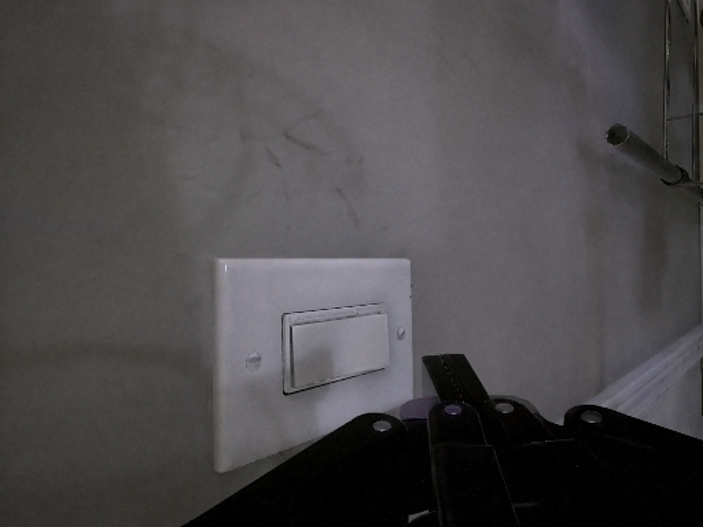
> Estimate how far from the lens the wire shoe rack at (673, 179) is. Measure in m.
0.683m
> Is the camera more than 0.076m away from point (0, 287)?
Yep
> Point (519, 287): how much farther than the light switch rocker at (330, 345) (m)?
0.172m
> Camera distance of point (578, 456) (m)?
0.095m
